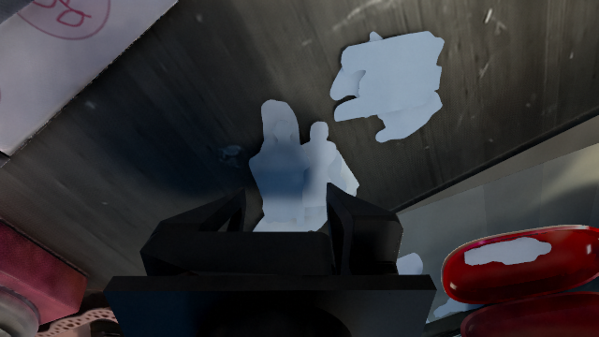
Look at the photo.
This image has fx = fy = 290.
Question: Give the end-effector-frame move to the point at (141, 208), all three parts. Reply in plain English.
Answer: Reaching the point at (141, 208) means the fingers travel 11.6 centimetres left, 3.1 centimetres down and 2.6 centimetres forward.

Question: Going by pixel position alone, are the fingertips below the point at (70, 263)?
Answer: No.

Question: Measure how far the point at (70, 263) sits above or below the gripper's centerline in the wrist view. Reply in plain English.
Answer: Aligning the fingers with the point at (70, 263), as seen in the wrist camera, takes a vertical move of 9.0 centimetres down.

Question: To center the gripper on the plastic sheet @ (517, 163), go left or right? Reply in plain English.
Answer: For alignment with the plastic sheet @ (517, 163), the direction of travel is right.

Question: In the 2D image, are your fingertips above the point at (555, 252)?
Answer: Yes.

